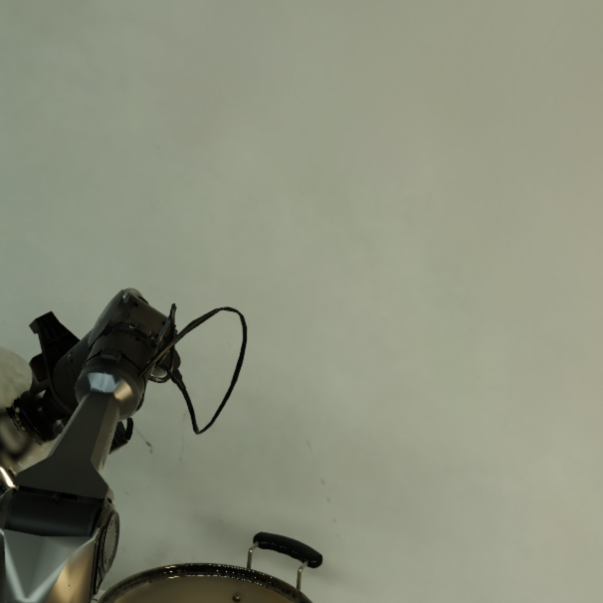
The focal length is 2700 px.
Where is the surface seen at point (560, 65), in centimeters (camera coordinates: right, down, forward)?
(23.7, -21.6, 247.0)

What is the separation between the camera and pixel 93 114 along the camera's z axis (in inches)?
106.45

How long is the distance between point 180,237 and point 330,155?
0.199 meters

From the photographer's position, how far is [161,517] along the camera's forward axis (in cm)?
285.1

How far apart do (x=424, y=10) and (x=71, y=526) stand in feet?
2.056

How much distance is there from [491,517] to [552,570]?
0.080m

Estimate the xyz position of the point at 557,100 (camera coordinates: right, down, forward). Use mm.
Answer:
(236, -185, 2484)

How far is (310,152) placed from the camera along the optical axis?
261.4cm

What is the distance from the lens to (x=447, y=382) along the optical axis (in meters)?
2.643

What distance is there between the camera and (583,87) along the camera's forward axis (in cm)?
246.8

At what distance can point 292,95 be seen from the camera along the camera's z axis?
8.529 ft

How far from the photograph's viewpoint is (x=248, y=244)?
2.682m

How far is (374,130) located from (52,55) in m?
0.352

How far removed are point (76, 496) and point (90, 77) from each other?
22.54 inches

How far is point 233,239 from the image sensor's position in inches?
105.80

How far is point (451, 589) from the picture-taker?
2.730 metres

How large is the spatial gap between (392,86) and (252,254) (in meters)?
0.246

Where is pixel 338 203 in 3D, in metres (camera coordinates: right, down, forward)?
(0.036, -0.095, 2.621)
